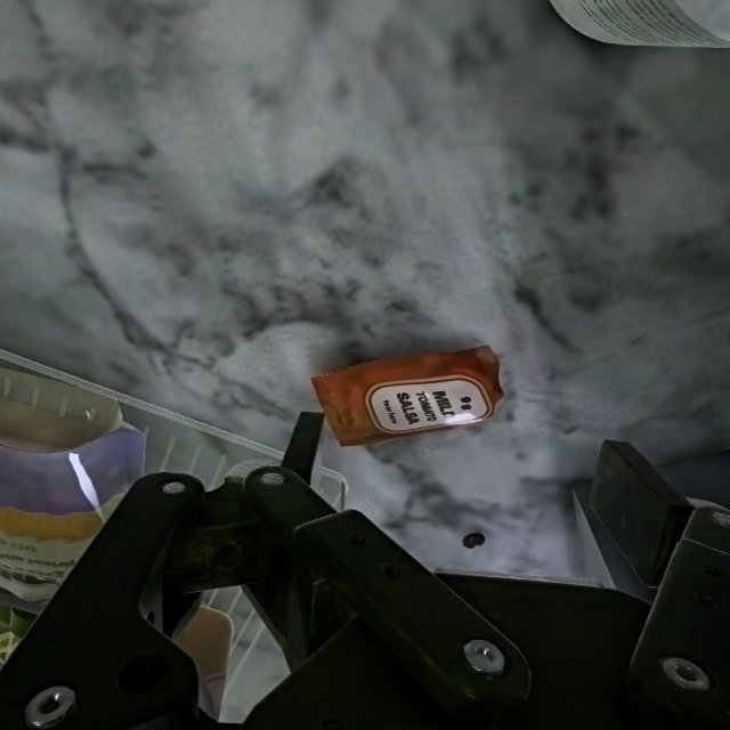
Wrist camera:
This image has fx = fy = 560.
Prompt: How far back from the lens is the sachet at (363, 396), in metres?
Response: 0.191 m.

Prompt: Determine whether the spot at pixel (483, 713) is positioned at a distance of less than 0.03 m from the camera. True or false?
Response: False.

Prompt: Can you tell if the spot at pixel (205, 37) is closer to the camera than the spot at pixel (598, 595)? True or false?
Response: False.

Prompt: depth of the spot at pixel (469, 107)
(in metres)
Response: 0.152 m.

Prompt: Range to the spot at pixel (606, 327), in metres?
Response: 0.185 m.

Prompt: Does the spot at pixel (26, 639) appear closer to the camera than the spot at pixel (499, 193) in this picture? True or false?
Response: True.

